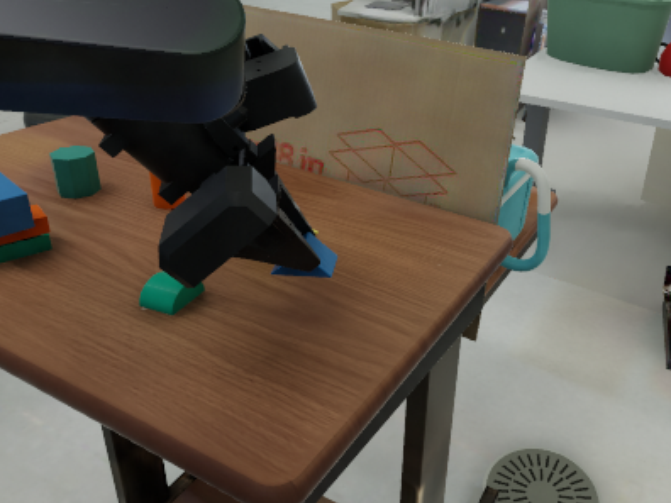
Question: Does the blue block at (x=2, y=200) sit beyond the 0.81 m mark from the camera? True or false?
Answer: false

Question: Does the spot at pixel (x=7, y=392) sit beyond the 3 m mark from the camera? True or false?
Answer: false

Question: Does the green rectangular block at (x=24, y=246) sit beyond the 0.3 m mark from the camera? True or false?
Answer: true

